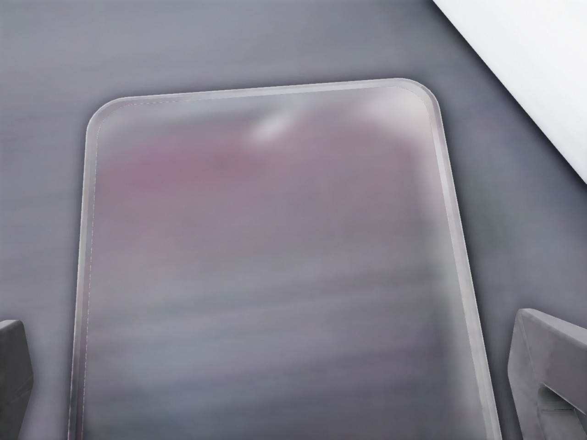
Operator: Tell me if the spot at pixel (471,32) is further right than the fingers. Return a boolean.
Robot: True
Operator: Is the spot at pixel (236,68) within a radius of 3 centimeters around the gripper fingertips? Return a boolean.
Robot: False
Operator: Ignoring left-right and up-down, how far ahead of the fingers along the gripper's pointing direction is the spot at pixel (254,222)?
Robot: 2.4 centimeters.
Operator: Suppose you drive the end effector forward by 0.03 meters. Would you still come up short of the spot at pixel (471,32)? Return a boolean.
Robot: True
